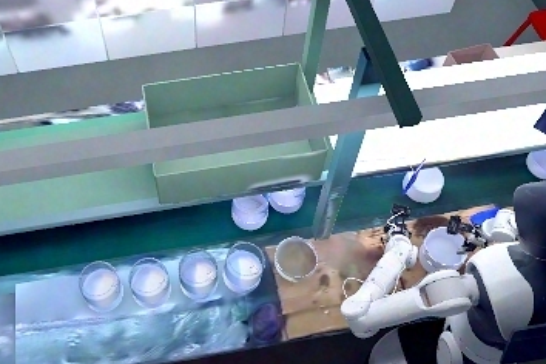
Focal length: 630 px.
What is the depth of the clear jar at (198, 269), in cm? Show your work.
Physical size ≈ 19.2 cm
Endpoints: (198, 248), (198, 299)
Size in the image = 299 − 248 = 51 px
Distance from the camera = focal length × physical size / size in the image = 630 × 19.2 / 51 = 237.2 cm
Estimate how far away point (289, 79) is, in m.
2.432
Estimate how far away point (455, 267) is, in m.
2.421
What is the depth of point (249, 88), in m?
2.439
